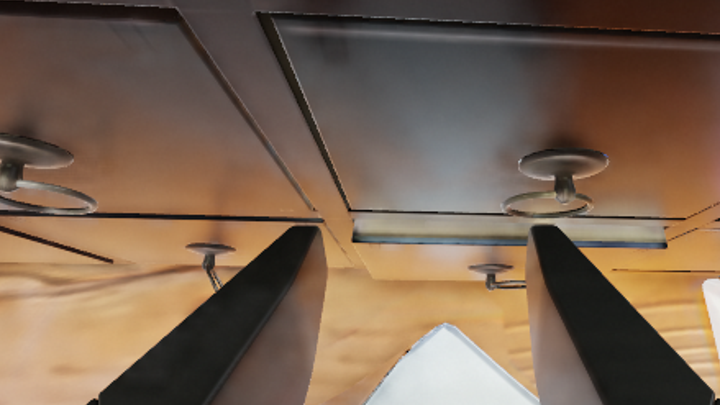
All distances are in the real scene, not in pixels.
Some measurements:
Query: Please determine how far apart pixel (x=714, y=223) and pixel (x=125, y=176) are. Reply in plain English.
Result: The straight-line distance between pixel (x=714, y=223) and pixel (x=125, y=176) is 144 millimeters.
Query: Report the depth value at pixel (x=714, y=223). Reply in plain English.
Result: The scene depth at pixel (x=714, y=223) is 136 millimeters.
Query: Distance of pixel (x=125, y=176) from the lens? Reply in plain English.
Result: Pixel (x=125, y=176) sits 120 millimeters from the camera.
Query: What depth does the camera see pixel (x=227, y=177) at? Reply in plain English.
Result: From the lens, pixel (x=227, y=177) is about 117 millimeters away.
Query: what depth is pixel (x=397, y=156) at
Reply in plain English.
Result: The camera is separated from pixel (x=397, y=156) by 100 millimeters.
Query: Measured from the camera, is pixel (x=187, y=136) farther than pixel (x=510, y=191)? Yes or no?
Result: no
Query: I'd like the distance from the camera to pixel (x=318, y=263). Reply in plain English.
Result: Pixel (x=318, y=263) has a depth from the camera of 83 millimeters.
